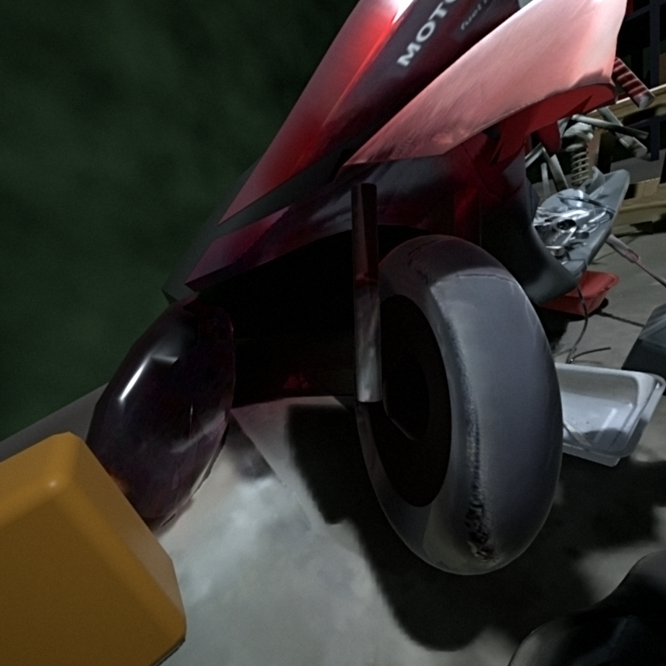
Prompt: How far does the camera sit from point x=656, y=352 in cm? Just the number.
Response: 64.3

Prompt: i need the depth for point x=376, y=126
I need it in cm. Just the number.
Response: 86.6

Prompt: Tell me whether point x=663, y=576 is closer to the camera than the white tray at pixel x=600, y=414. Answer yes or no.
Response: Yes.

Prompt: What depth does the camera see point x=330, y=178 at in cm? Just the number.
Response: 88.4

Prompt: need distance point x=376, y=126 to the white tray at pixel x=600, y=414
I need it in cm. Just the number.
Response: 76.7

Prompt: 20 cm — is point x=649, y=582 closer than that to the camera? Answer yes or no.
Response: No.

